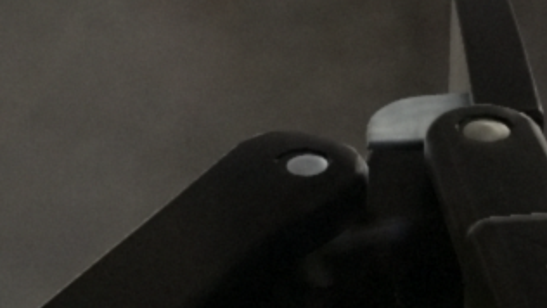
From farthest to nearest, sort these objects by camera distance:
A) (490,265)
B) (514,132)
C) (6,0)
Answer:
(6,0)
(514,132)
(490,265)

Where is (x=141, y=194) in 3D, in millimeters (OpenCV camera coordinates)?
(-22, 7, 209)

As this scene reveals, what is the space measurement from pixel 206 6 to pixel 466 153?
0.283 ft

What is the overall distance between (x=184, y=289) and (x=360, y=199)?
0.076 feet

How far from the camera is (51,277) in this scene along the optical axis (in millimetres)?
215

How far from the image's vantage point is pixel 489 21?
0.495 ft

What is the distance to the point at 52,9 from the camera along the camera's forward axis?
196 millimetres

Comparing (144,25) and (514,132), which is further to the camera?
(144,25)

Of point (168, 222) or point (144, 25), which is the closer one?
point (168, 222)

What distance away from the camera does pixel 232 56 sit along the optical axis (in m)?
0.199

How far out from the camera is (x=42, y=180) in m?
0.207

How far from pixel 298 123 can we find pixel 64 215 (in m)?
0.043

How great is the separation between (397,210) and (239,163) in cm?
1.6

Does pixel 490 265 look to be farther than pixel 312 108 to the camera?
No

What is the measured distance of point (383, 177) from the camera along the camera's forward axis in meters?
0.126

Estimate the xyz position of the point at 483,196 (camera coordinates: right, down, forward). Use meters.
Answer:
(0.019, 0.004, 0.111)

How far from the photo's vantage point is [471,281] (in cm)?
10.4

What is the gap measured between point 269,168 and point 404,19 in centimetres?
8.5

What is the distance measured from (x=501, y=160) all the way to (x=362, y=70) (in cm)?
8.5

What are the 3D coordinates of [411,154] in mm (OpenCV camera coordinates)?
(15, 0, 130)

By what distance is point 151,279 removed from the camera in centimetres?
10.3

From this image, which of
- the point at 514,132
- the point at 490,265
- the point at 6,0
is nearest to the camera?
the point at 490,265

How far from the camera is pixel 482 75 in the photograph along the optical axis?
0.139m
